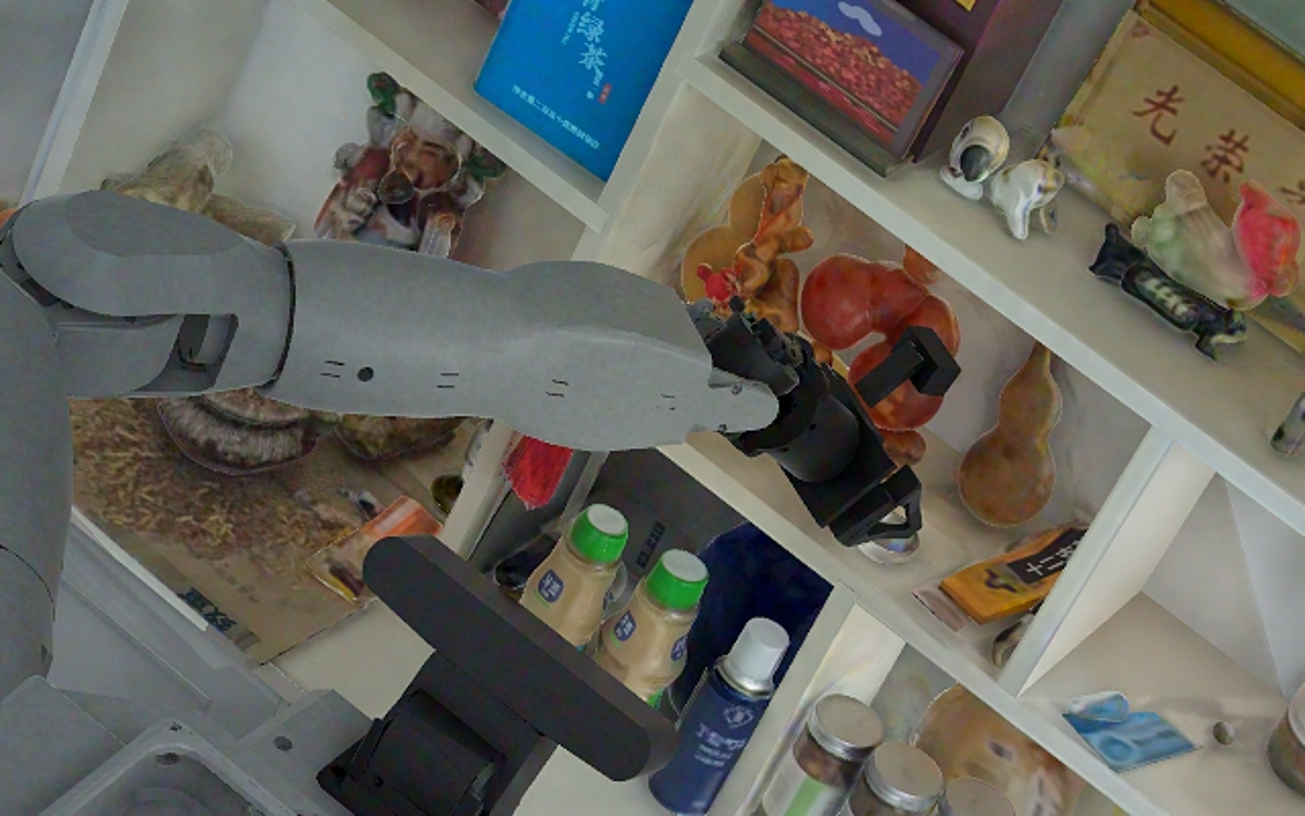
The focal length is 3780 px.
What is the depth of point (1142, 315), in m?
2.497
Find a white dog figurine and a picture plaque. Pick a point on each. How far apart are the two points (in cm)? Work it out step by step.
White dog figurine: at (985, 139), depth ≈ 249.7 cm
Picture plaque: at (861, 80), depth ≈ 250.5 cm
Difference across the image ≈ 9.1 cm
Depth difference = 250.5 - 249.7 = 0.8 cm
Straight-line distance = √(difference across the image² + depth difference²) = √(9.1² + 0.8²) = 9.1 cm
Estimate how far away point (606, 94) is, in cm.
260.4
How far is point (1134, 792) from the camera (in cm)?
253.4
